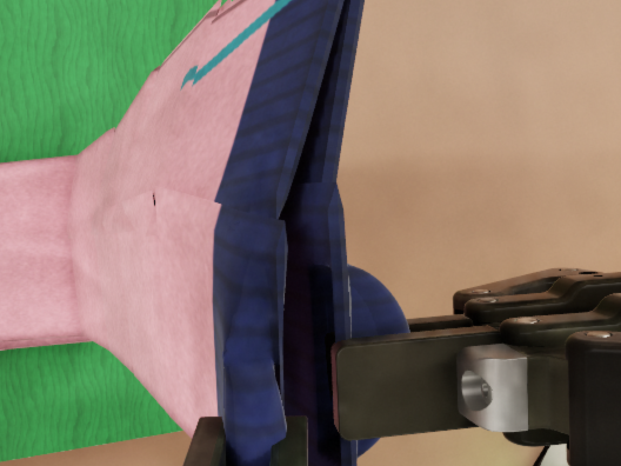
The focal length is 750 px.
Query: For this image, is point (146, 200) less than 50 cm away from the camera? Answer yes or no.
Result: yes
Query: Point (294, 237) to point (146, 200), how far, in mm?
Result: Roughly 82 mm.
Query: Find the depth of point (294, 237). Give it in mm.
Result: Roughly 180 mm from the viewpoint.
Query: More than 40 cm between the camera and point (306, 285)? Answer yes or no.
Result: no
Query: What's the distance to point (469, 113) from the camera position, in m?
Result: It's about 0.71 m away.
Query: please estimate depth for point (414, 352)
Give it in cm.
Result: Roughly 16 cm.
